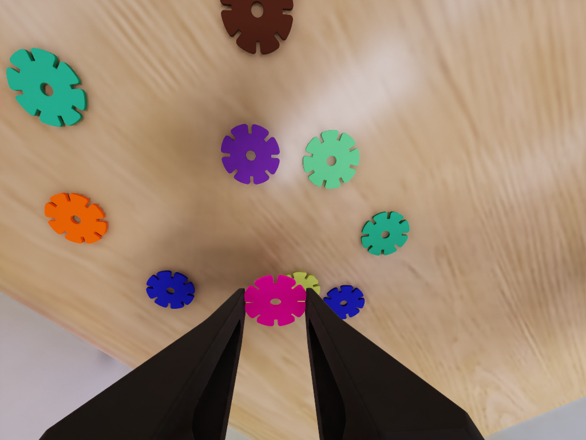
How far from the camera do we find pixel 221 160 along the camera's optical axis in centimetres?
12.3

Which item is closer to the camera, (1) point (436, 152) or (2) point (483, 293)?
(1) point (436, 152)

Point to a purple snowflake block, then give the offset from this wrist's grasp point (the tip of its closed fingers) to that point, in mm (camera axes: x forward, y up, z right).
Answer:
(264, 153), offset (8, 78, -7)

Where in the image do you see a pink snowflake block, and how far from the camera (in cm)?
(287, 305), 11.1 cm

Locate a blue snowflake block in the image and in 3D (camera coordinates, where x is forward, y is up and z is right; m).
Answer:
(178, 282), at (0.150, -0.044, -0.080)

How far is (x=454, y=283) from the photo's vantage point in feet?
0.551

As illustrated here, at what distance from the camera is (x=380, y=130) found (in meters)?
0.122

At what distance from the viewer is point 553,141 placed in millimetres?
130

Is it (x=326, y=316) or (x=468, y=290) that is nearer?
(x=326, y=316)

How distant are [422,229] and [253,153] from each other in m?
0.124

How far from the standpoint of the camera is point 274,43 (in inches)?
4.01

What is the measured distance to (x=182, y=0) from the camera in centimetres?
9.6

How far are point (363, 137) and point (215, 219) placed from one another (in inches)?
4.04

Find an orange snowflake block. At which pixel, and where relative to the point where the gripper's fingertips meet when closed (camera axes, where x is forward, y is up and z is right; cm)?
(94,214), offset (1.6, 4.4, -11.0)

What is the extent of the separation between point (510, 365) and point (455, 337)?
8.2 centimetres

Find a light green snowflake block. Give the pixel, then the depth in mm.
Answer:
(340, 145), 121 mm

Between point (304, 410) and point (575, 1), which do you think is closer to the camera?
point (575, 1)

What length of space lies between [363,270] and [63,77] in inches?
7.92

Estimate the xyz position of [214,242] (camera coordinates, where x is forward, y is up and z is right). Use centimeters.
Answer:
(14.2, -1.5, -5.2)

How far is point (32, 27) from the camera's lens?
0.317 ft

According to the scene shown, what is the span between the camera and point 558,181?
140 mm

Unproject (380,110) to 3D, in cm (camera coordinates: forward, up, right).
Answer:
(11.8, 6.0, 4.8)

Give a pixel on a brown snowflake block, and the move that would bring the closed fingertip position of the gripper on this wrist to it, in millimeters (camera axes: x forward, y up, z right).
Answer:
(262, 28), offset (-13, 129, -5)
